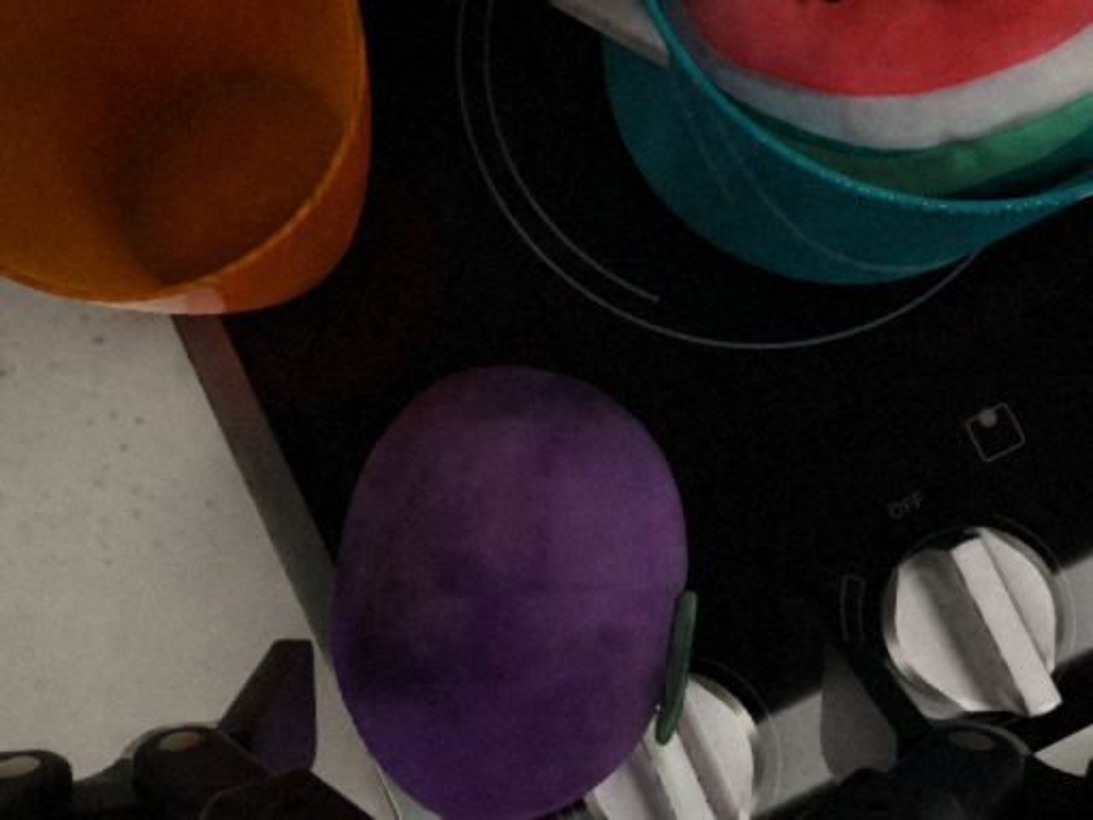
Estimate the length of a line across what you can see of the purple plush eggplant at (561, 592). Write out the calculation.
Real size ≈ 6.8 cm
Edge pixels: (333, 592), (693, 592)
Size in the image = 693 − 333 = 360 px
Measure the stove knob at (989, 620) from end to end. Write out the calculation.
Real size ≈ 4.2 cm
Edge pixels: (877, 617), (1064, 623)
Size in the image = √((1064 − 877)² + (623 − 617)²) = 187 px
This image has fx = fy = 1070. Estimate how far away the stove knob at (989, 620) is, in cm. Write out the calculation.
Distance from the camera = focal length × real size ÷ size in the image = 1070 × 4.2 ÷ 187 = 24.0 cm
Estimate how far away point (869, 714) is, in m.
0.154
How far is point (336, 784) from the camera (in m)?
0.243
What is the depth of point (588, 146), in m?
0.252
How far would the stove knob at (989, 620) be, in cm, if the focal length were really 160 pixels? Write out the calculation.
Distance from the camera = focal length × real size ÷ size in the image = 160 × 4.2 ÷ 187 = 3.6 cm
